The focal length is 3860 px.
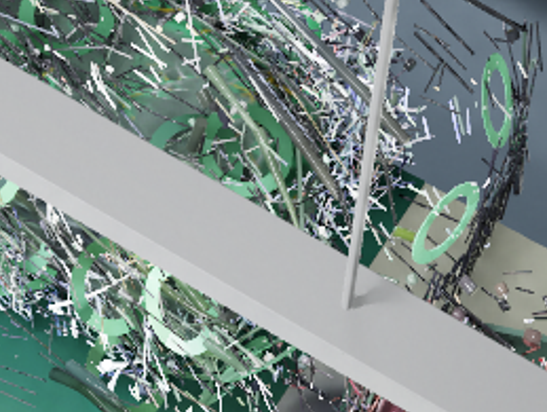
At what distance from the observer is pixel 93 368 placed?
9.020ft

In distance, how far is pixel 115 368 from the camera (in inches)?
109.25

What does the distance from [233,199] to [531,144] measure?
1859mm

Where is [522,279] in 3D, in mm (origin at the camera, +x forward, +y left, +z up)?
(2853, -184, -55)

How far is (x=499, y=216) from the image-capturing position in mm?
2867

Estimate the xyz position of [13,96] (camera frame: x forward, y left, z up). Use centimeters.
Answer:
(188.2, 12.7, 5.3)

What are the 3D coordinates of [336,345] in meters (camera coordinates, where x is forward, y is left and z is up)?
(1.838, -0.030, -0.066)

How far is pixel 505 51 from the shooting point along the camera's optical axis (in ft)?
12.273

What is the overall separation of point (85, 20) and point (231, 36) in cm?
15.2

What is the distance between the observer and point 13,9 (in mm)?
2699

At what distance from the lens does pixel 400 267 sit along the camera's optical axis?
2.854 metres

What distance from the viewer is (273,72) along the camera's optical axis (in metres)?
2.612

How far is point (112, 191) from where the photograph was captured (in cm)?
186.5

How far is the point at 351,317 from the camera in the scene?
1.844m

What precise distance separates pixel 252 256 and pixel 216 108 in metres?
0.753
